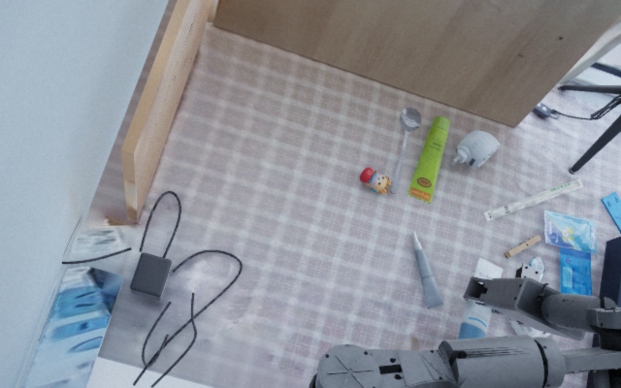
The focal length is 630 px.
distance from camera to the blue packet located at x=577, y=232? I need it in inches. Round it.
43
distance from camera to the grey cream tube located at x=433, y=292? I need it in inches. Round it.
39
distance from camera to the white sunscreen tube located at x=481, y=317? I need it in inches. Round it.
37
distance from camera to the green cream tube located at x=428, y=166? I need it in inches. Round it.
41
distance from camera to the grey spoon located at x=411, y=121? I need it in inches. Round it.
43
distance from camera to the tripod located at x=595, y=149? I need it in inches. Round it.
43
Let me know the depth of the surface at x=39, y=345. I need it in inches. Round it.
32
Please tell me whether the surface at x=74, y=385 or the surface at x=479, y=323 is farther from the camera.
surface at x=479, y=323
